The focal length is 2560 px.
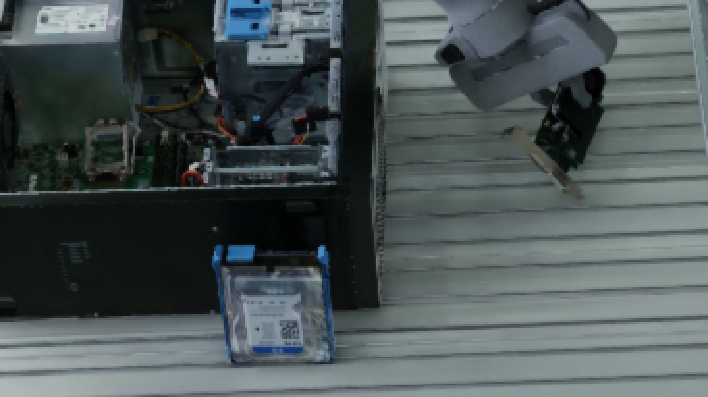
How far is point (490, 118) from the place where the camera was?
9.479ft

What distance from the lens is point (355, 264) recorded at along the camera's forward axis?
2651 millimetres

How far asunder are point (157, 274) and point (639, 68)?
637mm

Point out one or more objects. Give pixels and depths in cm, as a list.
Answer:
- graphics card [562, 128]: 279.8 cm
- disk [259, 318]: 260.8 cm

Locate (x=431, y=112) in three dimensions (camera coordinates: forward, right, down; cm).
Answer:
(290.3, 8.8, -9.7)

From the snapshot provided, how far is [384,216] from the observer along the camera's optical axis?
277.3 centimetres

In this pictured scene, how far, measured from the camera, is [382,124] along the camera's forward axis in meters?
2.760

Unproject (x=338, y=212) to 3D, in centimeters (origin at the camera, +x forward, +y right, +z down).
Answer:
(259.2, -1.6, 1.5)

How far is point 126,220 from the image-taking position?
260.7cm

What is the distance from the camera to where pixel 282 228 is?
2610 mm

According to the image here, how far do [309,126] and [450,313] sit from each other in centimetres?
24.9

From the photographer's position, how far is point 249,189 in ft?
8.501

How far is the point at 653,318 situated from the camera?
8.763ft

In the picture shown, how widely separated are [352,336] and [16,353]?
35.4 centimetres
